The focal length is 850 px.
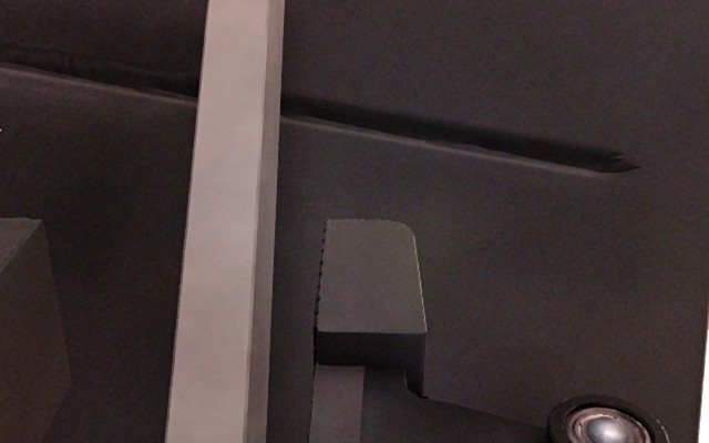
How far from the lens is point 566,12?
224 millimetres

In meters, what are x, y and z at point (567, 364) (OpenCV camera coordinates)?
(0.045, 0.031, 0.181)

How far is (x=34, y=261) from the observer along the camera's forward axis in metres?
0.075

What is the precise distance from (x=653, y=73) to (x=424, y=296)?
85mm

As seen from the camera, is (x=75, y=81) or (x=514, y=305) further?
(x=75, y=81)

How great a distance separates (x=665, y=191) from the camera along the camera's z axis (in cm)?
19.9

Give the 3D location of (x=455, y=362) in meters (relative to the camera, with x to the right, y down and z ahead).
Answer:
(0.022, 0.030, 0.182)

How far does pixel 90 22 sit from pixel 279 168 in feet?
0.221

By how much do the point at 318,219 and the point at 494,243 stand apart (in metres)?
0.041

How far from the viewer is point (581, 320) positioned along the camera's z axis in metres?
0.186

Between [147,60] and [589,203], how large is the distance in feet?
0.375

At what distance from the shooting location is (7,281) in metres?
0.069

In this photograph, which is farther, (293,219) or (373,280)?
(293,219)

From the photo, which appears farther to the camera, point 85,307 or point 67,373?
point 85,307

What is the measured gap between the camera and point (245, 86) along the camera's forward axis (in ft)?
0.340

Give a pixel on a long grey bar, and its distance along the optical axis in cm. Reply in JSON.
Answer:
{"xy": [233, 377], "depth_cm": 8.7}

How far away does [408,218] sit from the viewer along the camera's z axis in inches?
7.75

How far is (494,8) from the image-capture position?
8.86 inches
